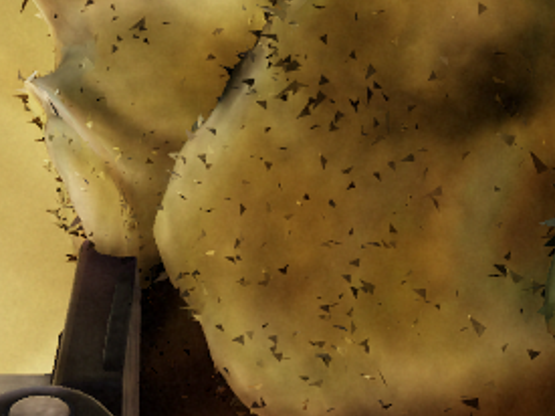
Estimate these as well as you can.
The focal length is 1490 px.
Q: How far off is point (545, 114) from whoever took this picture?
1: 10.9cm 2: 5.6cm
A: 1
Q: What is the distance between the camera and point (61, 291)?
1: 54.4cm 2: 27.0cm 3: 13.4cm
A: 2
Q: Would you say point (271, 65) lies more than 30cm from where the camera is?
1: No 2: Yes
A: 1
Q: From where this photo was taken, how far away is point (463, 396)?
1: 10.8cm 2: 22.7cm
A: 1
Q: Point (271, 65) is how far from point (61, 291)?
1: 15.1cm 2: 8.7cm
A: 1
